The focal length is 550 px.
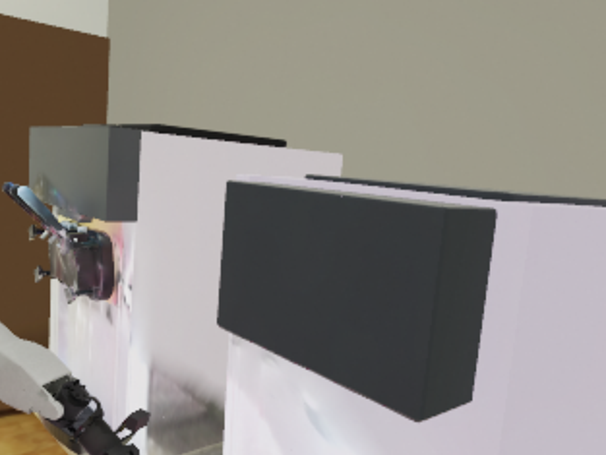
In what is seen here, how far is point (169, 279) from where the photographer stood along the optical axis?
4.016 ft

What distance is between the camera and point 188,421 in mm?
1315

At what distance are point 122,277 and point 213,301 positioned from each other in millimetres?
228

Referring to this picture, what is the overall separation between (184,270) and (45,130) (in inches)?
20.64

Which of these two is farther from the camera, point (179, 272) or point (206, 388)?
point (206, 388)

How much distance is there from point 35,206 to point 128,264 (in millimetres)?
245

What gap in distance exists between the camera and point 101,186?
1.119 meters

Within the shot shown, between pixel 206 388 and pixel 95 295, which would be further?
pixel 206 388

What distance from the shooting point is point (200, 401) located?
1.332 m

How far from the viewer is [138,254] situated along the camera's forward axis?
3.814ft

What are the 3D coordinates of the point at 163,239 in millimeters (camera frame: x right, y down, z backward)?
(-314, 26, -1200)

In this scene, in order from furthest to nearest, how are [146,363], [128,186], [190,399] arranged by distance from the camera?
[190,399], [146,363], [128,186]

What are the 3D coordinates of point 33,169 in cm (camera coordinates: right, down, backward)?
(-72.6, -15.4, -144.6)

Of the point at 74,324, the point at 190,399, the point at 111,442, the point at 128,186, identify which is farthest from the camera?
the point at 74,324

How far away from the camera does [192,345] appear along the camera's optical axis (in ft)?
4.245

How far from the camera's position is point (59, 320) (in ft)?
4.957

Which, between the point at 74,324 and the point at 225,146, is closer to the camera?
the point at 225,146

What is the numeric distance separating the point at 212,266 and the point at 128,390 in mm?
333

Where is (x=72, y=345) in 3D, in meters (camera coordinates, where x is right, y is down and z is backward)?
(-0.655, 0.331, -1.512)

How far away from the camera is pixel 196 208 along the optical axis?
1.250 meters

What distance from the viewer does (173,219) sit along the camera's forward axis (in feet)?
3.973

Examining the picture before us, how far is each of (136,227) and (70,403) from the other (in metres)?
0.371

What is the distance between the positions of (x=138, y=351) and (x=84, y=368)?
344 mm
